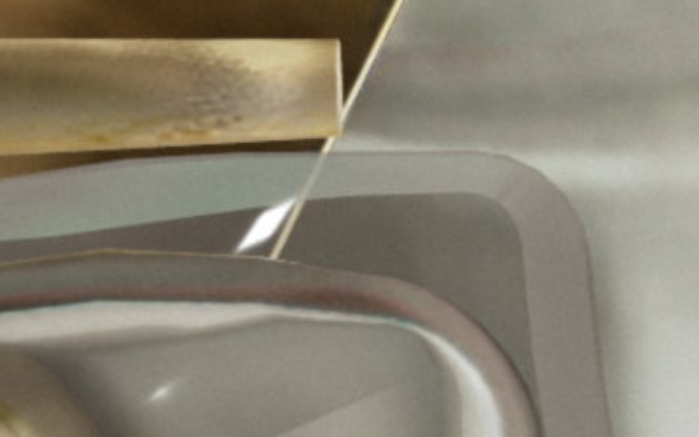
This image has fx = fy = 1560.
> When you look at this picture and think about how far things are from the camera, which would you say is nearer, the surface at (97, 47) or the surface at (162, 312)?
the surface at (97, 47)
> When you look at this picture and think about how far things are from the camera, which would you say is nearer, the surface at (507, 364) or the surface at (27, 77)?
the surface at (27, 77)
> When you look at this picture and think about how far things are from the camera, which would you say is nearer, the surface at (189, 270) or the surface at (237, 87)?
the surface at (237, 87)
> Report the depth value at the surface at (183, 51).
18.3 cm
> I'd like to know the distance between the surface at (27, 77) and the surface at (237, 87).
2.5 cm
> Next, the distance between the surface at (507, 364) and the surface at (97, 47).
7.1 cm
